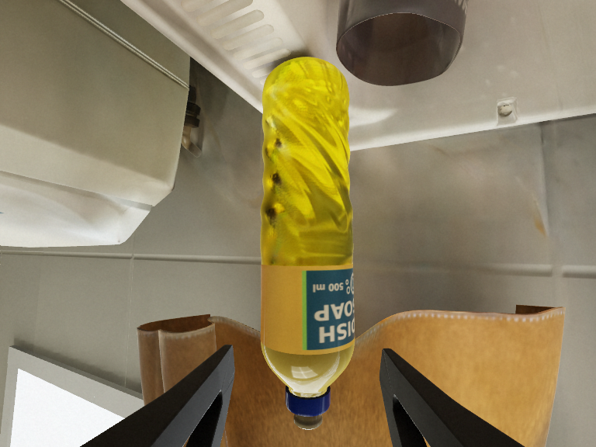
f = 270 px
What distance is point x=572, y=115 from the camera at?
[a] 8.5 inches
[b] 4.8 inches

a

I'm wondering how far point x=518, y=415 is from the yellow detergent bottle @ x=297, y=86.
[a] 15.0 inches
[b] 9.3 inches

b

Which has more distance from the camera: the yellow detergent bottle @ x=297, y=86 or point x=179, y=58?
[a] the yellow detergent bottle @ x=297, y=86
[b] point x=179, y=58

b

